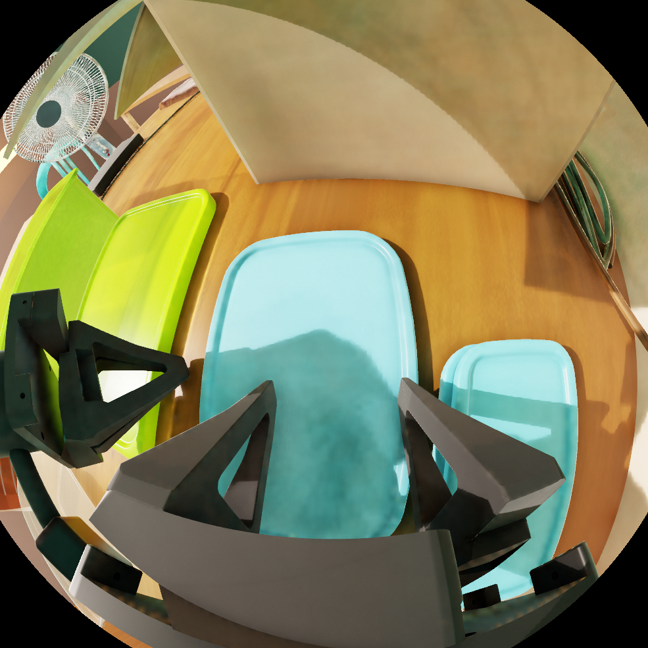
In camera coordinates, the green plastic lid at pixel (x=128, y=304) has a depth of 17.6cm.
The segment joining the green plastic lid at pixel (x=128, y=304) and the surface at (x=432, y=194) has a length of 25.4cm.
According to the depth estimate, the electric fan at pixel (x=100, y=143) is 56.6cm from the camera.
